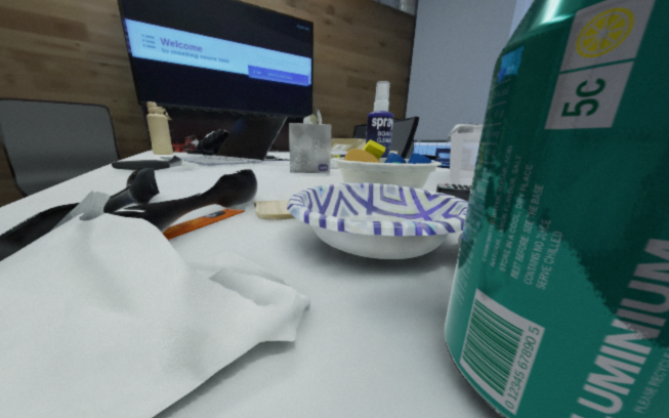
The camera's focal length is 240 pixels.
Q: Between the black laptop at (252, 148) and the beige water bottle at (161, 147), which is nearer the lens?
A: the black laptop
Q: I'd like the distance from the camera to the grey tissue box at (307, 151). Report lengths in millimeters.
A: about 686 millimeters
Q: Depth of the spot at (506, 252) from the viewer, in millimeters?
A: about 62 millimeters
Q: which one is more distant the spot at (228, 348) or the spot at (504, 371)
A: the spot at (228, 348)
